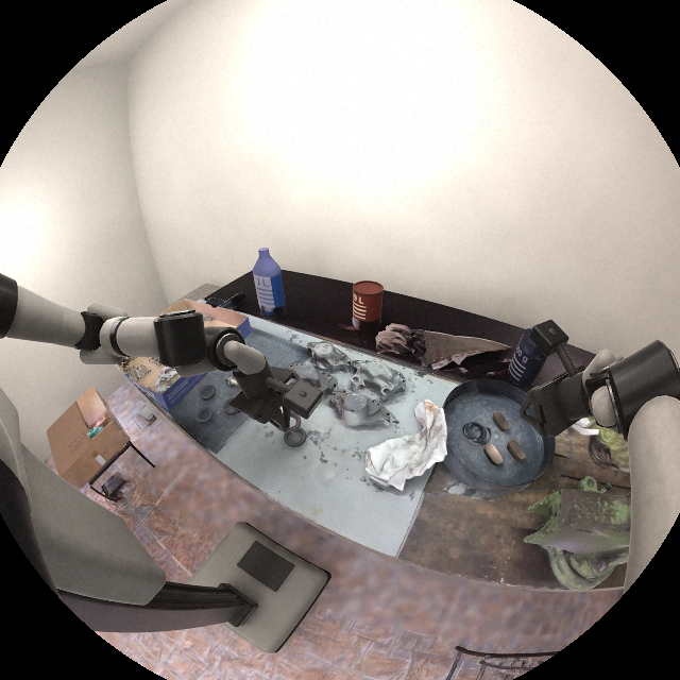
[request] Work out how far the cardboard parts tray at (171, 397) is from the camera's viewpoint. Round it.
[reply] ~20 inches
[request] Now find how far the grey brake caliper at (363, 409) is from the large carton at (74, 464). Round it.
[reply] ~58 inches
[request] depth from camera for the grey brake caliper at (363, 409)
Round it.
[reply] ~19 inches
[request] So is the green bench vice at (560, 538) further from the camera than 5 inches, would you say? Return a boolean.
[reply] true
